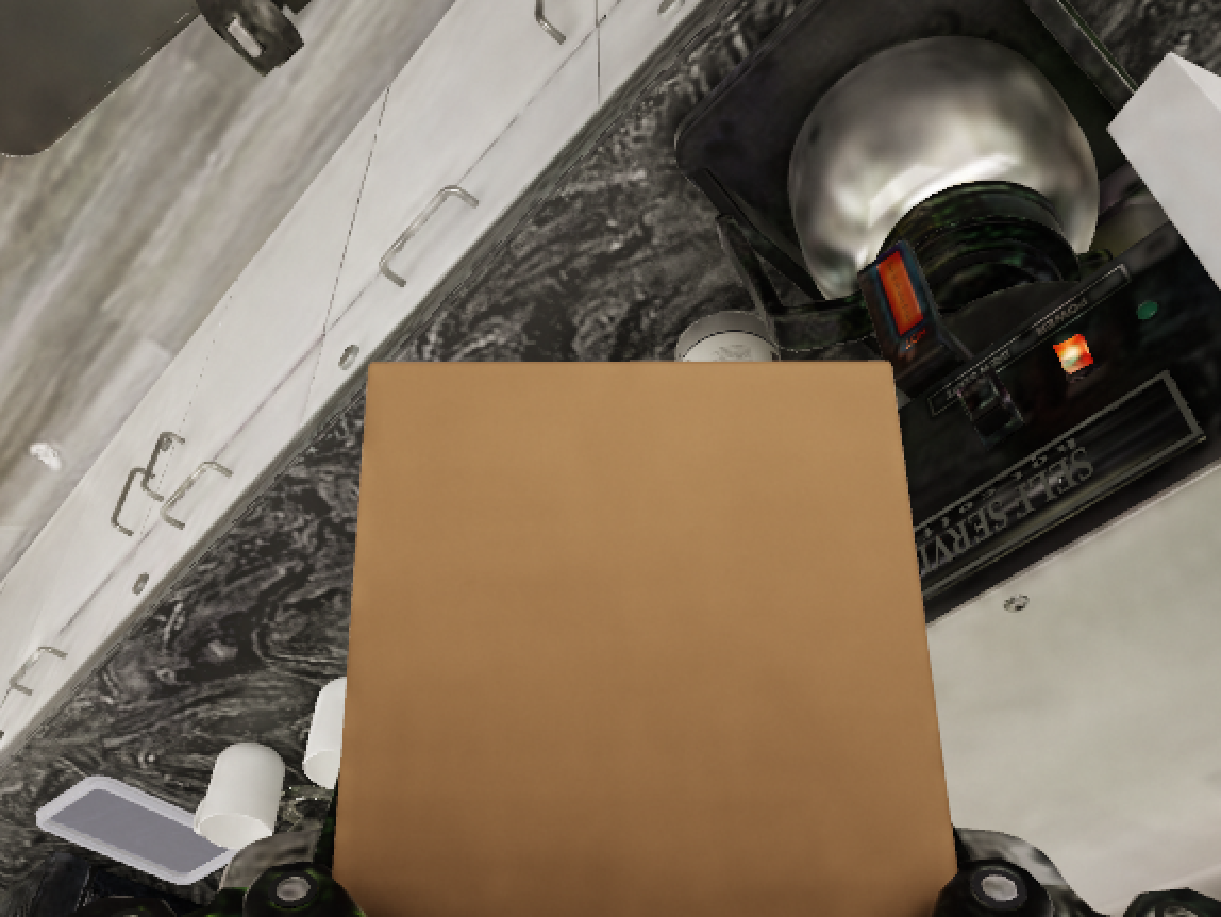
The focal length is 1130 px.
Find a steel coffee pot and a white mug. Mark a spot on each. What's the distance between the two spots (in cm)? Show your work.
Steel coffee pot: at (975, 147), depth ~ 61.1 cm
White mug: at (249, 777), depth ~ 120.8 cm
Offset across the image ~ 73.1 cm
Depth offset = 120.8 - 61.1 = 59.7 cm
Total distance = sqrt(offset across the image**2 + depth offset**2) = sqrt(73.1**2 + 59.7**2) = 94.4 cm
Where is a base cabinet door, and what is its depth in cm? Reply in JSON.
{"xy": [264, 320], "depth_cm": 138.3}
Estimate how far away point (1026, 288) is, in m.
0.512
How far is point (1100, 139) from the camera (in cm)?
71.4
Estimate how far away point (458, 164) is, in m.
1.021
